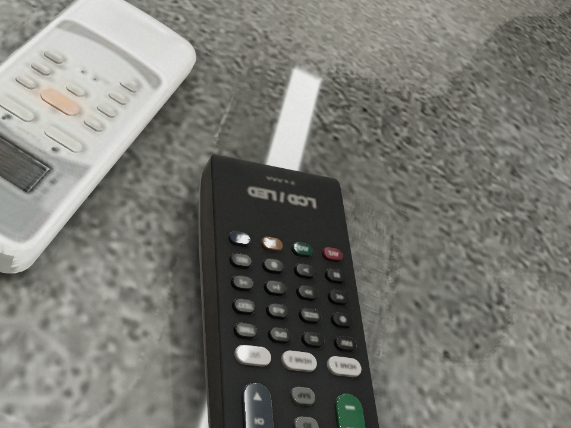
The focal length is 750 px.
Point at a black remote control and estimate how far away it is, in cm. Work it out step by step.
Position in the image: (274, 217)
Edges: (201, 295), (356, 287)
Apparent size = √((356 − 201)² + (295 − 287)²) = 155 px
True size ≈ 5.2 cm
Depth = focal length × true size / apparent size = 750 × 5.2 / 155 = 25.2 cm
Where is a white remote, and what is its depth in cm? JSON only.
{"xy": [51, 144], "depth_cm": 24.8}
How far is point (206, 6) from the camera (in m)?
0.35
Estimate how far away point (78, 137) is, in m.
0.25
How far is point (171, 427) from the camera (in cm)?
22.4
